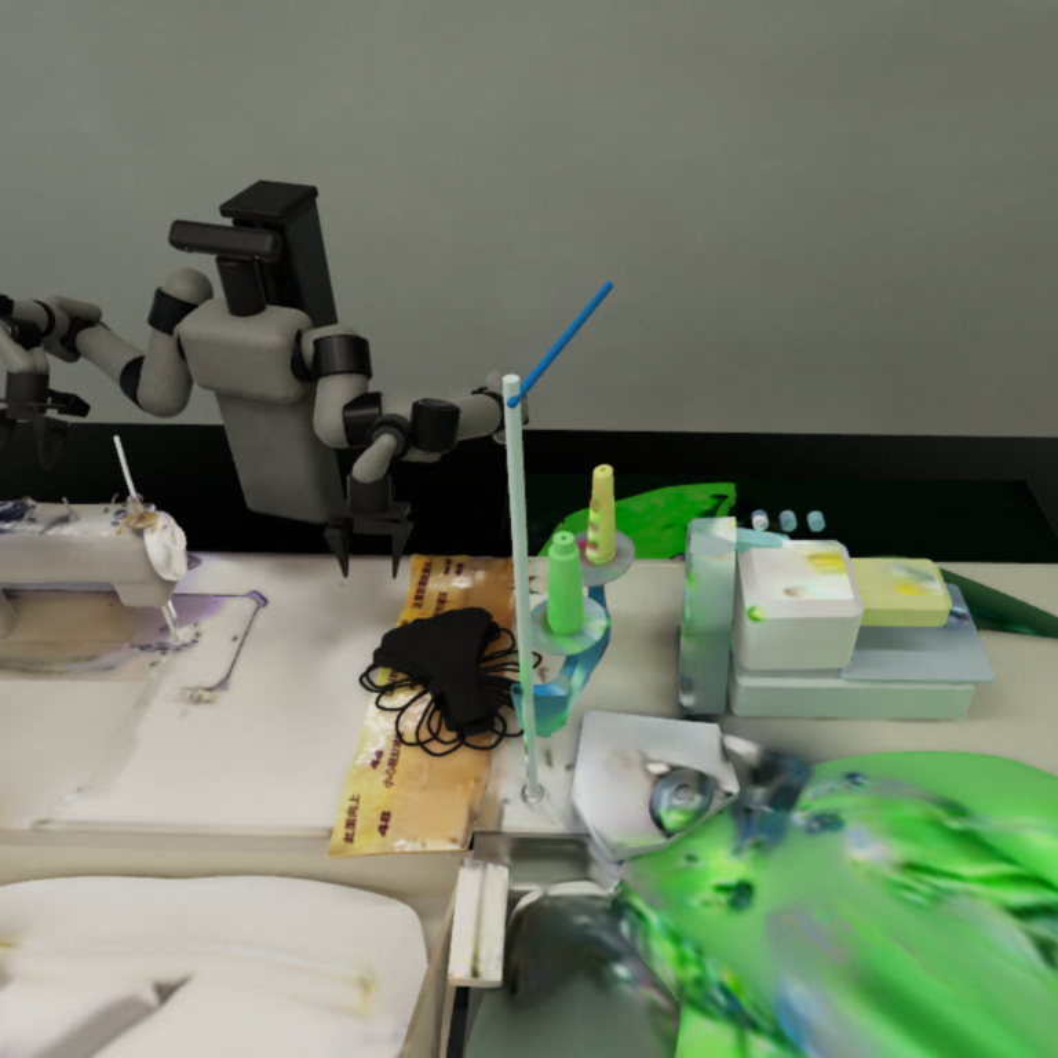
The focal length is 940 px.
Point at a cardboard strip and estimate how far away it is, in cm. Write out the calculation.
Position in the image: (408, 780)
Edge pixels: (349, 775), (479, 812)
Size in the image = √((479 − 349)² + (812 − 775)²) = 135 px
Physical size ≈ 18.3 cm
Distance = focal length × physical size / size in the image = 940 × 18.3 / 135 = 127.4 cm
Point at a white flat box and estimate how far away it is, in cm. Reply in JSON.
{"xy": [615, 794], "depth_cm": 120.4}
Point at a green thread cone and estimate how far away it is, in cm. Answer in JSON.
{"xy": [565, 605], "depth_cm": 113.9}
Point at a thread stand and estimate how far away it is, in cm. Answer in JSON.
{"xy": [583, 657], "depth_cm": 119.5}
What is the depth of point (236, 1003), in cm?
111.2
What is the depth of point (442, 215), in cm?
274.4
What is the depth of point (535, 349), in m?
3.019
